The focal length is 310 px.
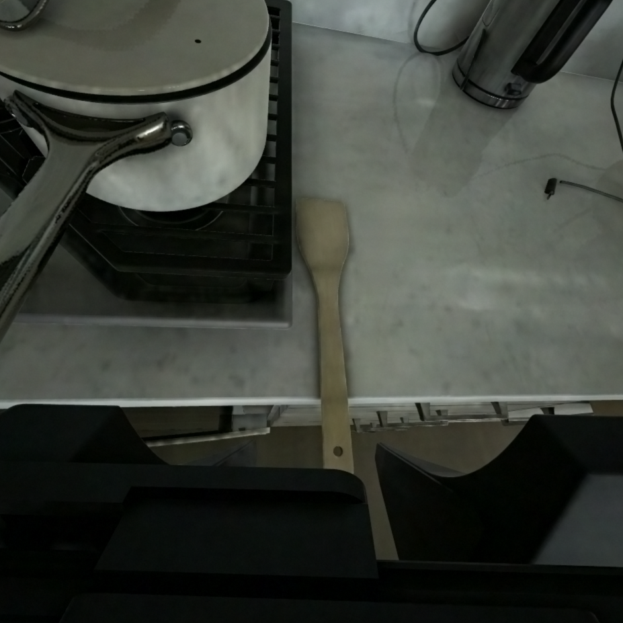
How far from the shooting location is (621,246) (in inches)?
17.07

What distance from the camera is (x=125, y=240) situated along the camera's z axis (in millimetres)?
330

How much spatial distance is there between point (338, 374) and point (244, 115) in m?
0.224

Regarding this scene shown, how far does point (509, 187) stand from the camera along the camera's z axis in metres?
0.445

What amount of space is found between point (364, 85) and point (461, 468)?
4.267ft

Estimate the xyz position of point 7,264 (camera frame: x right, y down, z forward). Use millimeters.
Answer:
(-119, -19, 119)

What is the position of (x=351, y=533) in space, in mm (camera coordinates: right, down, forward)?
(4, 25, 34)

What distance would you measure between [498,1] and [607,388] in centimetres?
54.5

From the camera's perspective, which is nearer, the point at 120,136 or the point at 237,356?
the point at 120,136

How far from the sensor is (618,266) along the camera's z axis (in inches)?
16.41

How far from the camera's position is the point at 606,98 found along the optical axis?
601 millimetres

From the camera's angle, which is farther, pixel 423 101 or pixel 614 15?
pixel 614 15

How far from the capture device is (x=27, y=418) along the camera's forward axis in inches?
1.88

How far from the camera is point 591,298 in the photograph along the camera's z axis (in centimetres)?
38.5

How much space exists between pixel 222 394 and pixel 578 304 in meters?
0.429

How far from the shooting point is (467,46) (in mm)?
503

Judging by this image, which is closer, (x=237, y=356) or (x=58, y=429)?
(x=58, y=429)

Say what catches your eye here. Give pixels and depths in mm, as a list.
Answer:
- wooden spatula [324,259]: 334 mm
- black stove grate [282,204]: 303 mm
